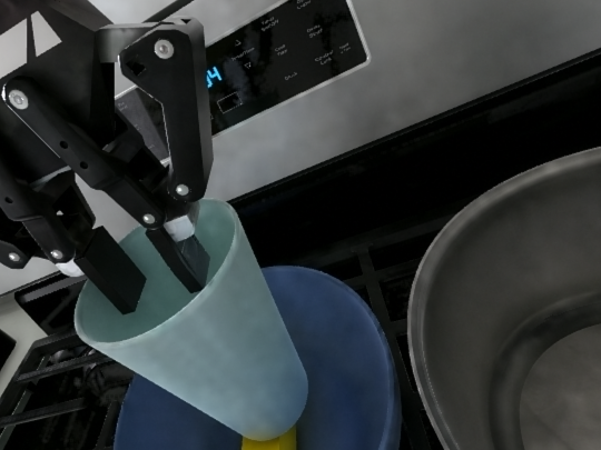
Prompt: Do you think the spot at pixel (541, 420) or the spot at pixel (357, 378) is closer to the camera?
Response: the spot at pixel (541, 420)

Prompt: Estimate the true distance between the spot at pixel (105, 289) and the spot at pixel (15, 403). Report lengths in millimetres.
Response: 385 millimetres

Prompt: Which sits further from the lens, the spot at pixel (18, 69) or the spot at pixel (105, 289)?
Response: the spot at pixel (105, 289)

